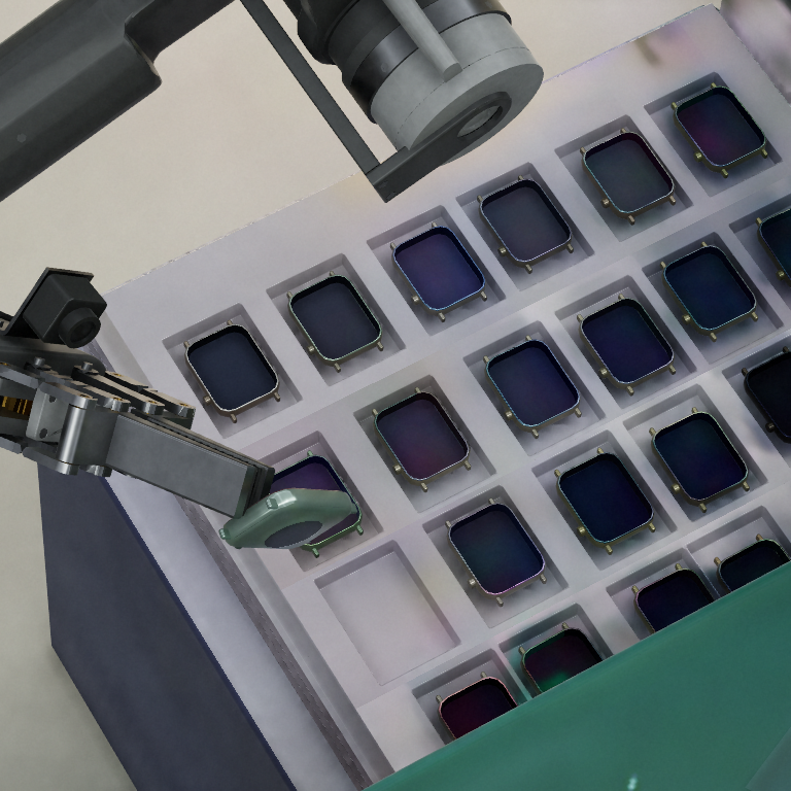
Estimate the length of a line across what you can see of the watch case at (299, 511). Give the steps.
True size ≈ 4.3 cm
Opposite edges: (240, 548), (334, 490)
Size in the image = sqrt((334 - 240)^2 + (548 - 490)^2) = 110 px
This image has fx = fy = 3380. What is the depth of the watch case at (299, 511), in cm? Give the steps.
Depth = focal length * true size / size in the image = 3380 * 4.3 / 110 = 132.1 cm
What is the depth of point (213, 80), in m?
2.376
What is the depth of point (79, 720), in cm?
214.5
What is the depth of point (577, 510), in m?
1.737
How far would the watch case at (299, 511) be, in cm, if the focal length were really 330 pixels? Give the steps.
Depth = focal length * true size / size in the image = 330 * 4.3 / 110 = 12.9 cm
